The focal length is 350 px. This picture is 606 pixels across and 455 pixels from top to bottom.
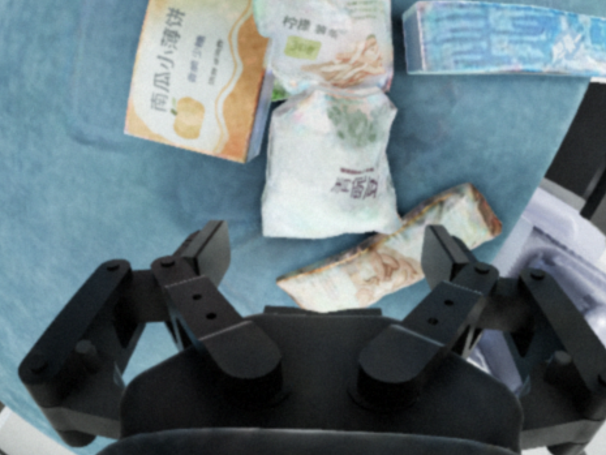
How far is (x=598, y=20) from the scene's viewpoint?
0.512 feet

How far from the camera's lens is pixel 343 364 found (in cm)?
7.1

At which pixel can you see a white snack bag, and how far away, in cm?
[349, 164], 21.7 cm

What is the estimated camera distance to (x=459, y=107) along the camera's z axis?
24.4cm

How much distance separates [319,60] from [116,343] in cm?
19.4

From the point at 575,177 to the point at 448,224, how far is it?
17.6 centimetres

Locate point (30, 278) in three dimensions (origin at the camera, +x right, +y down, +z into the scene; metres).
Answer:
(-0.364, 0.082, 0.366)

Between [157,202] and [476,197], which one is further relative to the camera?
[157,202]

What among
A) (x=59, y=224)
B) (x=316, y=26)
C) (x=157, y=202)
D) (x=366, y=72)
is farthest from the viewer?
(x=59, y=224)

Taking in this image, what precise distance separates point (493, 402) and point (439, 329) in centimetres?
2.1

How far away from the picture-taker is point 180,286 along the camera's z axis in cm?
8.8

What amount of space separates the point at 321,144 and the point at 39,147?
303mm

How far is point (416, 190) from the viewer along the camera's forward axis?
0.903 ft

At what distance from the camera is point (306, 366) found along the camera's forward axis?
7.0 cm

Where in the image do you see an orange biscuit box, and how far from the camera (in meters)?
(224,82), 0.209 meters

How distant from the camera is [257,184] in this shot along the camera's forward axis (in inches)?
11.22

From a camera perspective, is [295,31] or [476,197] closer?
[295,31]

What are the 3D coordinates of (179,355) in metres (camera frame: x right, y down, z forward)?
(-0.028, 0.030, 0.073)

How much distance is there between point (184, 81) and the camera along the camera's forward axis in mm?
210
